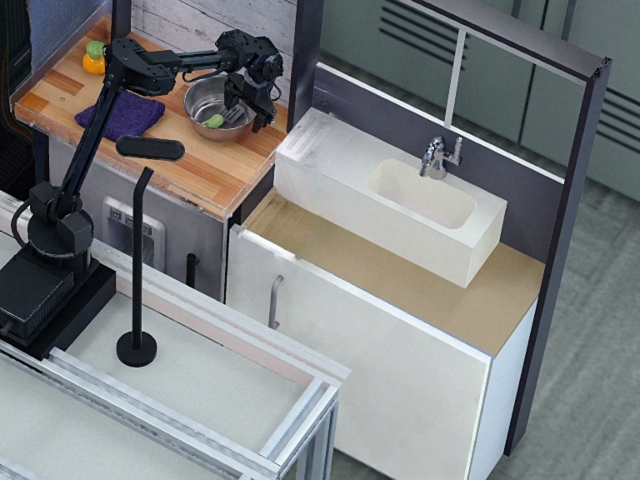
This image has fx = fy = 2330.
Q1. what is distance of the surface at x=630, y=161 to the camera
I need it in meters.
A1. 4.18 metres

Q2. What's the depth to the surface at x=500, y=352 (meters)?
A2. 3.53 metres

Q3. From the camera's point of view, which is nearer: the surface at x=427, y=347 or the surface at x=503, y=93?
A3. The surface at x=427, y=347

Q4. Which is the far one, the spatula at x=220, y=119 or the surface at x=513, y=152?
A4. The surface at x=513, y=152

